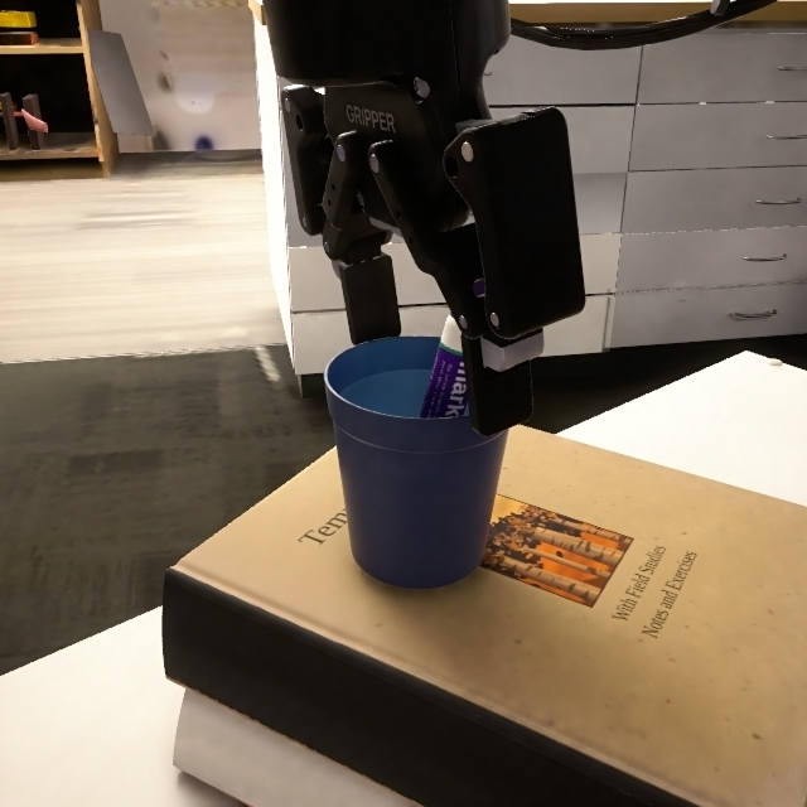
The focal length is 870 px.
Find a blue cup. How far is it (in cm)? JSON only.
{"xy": [434, 467], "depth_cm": 30.9}
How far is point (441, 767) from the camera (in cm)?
30.2
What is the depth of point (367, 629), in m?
0.324
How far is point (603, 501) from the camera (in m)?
0.404
